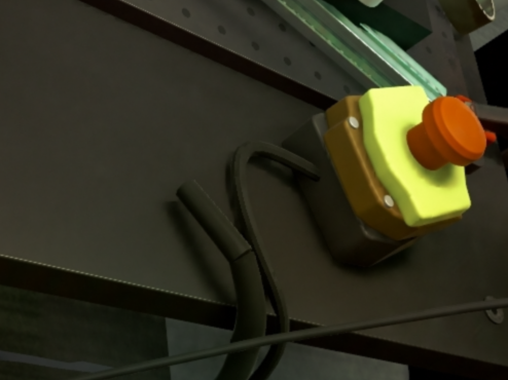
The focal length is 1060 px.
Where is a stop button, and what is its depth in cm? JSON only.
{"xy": [412, 193], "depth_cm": 56.1}
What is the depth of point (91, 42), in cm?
53.2
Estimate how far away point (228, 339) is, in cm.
173.1
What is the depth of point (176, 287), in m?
0.497
